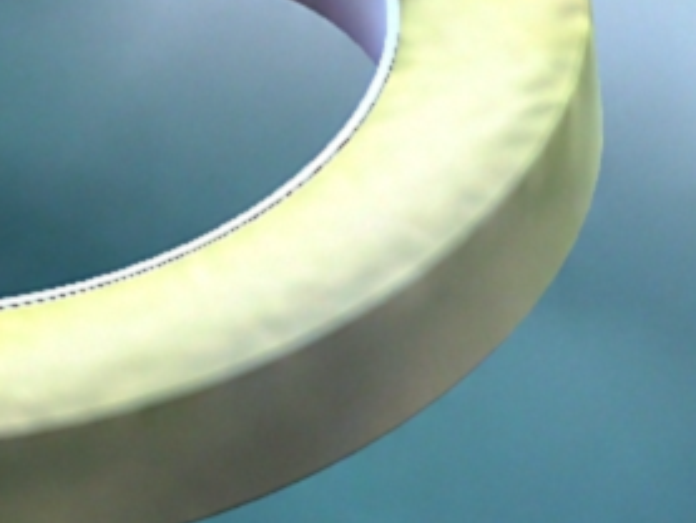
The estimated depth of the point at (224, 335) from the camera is 502 millimetres.
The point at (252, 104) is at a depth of 631 millimetres.
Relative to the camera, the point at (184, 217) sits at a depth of 616 millimetres.
